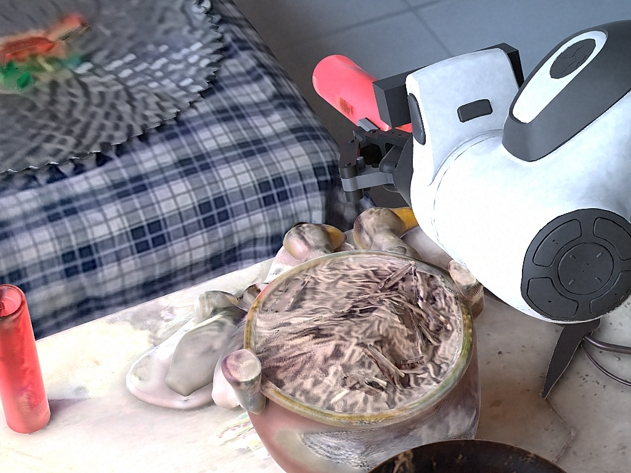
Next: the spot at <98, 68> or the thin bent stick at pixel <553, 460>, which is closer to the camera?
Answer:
The thin bent stick at pixel <553, 460>, it seems.
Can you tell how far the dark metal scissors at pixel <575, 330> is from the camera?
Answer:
5.2 feet.
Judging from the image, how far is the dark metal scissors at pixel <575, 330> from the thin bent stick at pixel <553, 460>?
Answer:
About 0.4 feet, straight-line.
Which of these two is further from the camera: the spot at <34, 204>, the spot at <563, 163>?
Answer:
The spot at <34, 204> is deeper.
